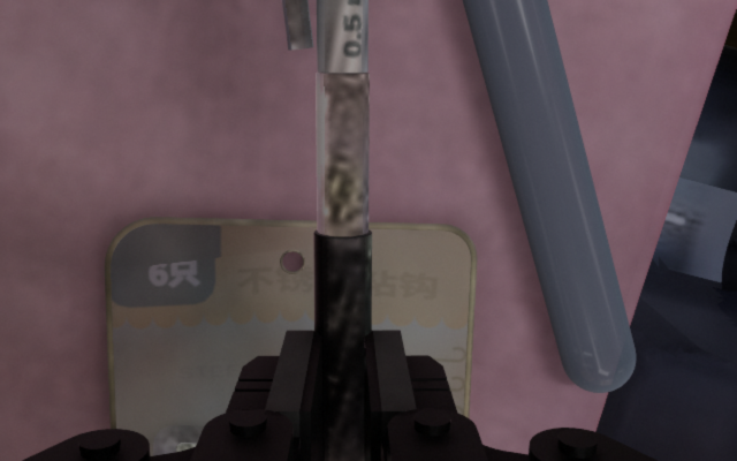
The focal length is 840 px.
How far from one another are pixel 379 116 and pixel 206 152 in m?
0.047

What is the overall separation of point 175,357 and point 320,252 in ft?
0.343

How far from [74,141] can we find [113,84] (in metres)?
0.019

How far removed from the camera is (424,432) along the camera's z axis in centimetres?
11.0

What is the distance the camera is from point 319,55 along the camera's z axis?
0.457 feet

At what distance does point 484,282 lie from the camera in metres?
0.233

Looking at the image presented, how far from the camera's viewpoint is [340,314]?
0.146 metres

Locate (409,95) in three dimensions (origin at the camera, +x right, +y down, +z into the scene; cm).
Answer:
(1.1, -3.6, 22.2)

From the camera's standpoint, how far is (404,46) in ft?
0.719

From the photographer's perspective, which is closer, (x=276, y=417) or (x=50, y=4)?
(x=276, y=417)

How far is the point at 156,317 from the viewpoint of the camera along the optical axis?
0.231m

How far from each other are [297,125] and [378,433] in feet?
0.392

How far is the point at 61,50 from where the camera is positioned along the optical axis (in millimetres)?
217

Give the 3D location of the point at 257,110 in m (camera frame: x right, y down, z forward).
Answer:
(-0.030, -0.032, 0.222)

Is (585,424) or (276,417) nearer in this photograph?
(276,417)

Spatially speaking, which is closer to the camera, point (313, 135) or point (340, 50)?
point (340, 50)

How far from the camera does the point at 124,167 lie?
0.224 m
